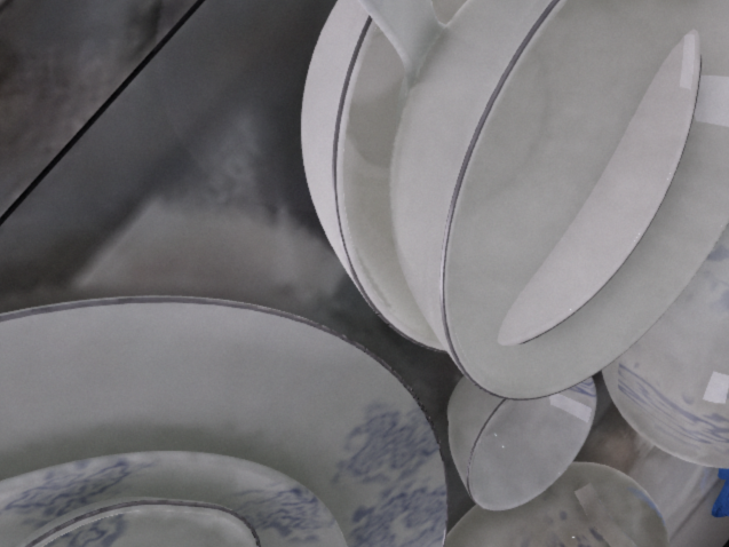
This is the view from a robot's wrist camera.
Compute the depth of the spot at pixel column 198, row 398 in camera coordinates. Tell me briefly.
Roughly 192 mm.
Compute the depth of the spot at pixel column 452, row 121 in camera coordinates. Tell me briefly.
Roughly 125 mm.
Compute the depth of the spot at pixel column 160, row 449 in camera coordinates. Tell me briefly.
Roughly 203 mm.
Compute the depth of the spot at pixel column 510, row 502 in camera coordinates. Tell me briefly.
Roughly 285 mm.
